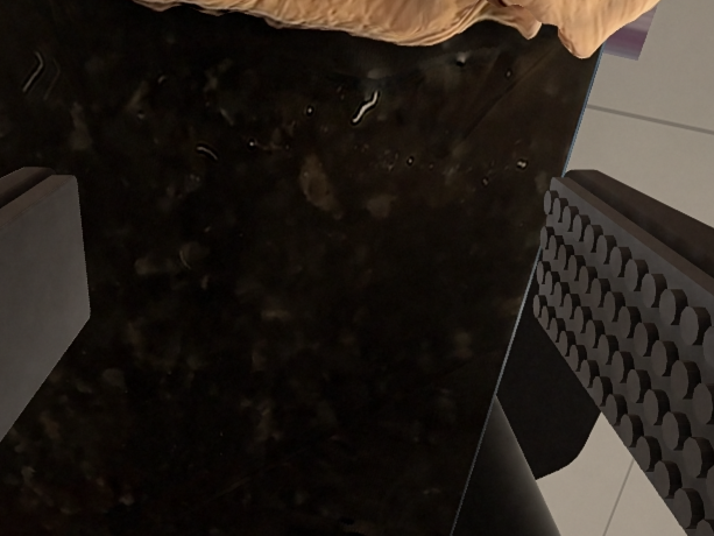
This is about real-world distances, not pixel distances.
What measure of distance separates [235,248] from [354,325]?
42 mm

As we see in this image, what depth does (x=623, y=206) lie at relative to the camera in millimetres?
86

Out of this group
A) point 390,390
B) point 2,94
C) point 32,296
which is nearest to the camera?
point 32,296

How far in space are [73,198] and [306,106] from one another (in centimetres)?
12.1

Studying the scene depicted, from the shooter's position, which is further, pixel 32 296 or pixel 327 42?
pixel 327 42

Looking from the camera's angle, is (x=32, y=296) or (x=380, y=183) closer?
(x=32, y=296)

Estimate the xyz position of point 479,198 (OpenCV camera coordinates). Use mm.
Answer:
(35, -20, 223)

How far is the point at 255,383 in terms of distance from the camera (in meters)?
0.24

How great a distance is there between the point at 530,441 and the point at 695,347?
1.01 m

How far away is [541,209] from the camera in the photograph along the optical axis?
225mm

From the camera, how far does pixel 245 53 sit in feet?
0.68

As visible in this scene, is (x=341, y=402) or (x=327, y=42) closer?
(x=327, y=42)

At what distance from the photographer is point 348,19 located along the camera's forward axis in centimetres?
20.1

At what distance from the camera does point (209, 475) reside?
0.25 meters

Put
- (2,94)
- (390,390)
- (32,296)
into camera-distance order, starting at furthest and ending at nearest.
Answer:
(390,390)
(2,94)
(32,296)

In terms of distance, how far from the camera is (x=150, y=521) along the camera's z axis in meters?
0.25

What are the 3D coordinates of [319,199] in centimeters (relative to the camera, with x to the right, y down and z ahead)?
(-1.1, -1.9, 22.1)

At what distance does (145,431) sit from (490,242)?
122mm

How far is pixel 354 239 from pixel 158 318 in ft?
0.21

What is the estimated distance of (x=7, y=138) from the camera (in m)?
0.21

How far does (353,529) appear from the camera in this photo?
0.26 meters

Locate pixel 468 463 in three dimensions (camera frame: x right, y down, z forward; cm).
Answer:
(3.6, 6.3, 25.1)

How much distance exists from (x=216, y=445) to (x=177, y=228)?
72mm
